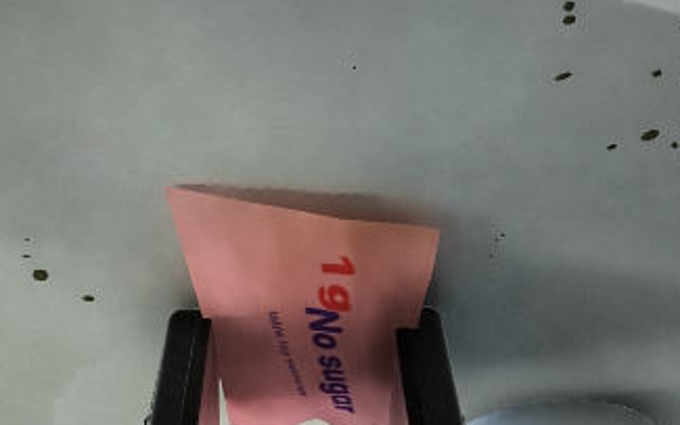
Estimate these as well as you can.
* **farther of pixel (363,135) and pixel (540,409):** pixel (540,409)
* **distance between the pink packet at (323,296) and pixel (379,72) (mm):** 36
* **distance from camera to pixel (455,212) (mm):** 121
